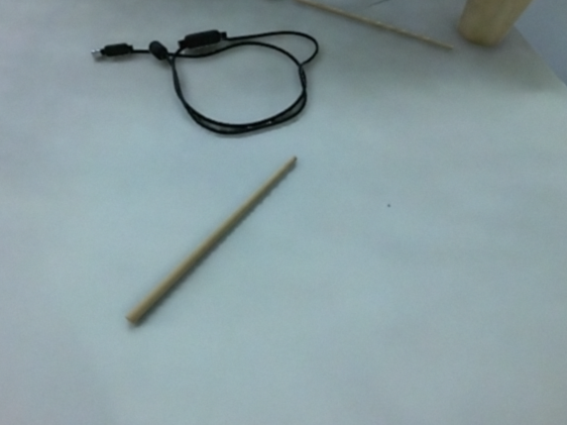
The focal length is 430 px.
1. Say the depth of the wooden chopstick @ column 136, row 316. No need to be exact.
I'd estimate 26 centimeters.
2. Say the depth of the coiled black cable @ column 193, row 43. No need to be exact.
I'd estimate 42 centimeters.
3. Say the depth of point column 93, row 173. No need to be exact.
I'd estimate 32 centimeters.
4. Say the depth of point column 321, row 356. No need to be exact.
I'd estimate 27 centimeters.
5. Say the depth of point column 336, row 184. No need to be exact.
I'd estimate 35 centimeters.
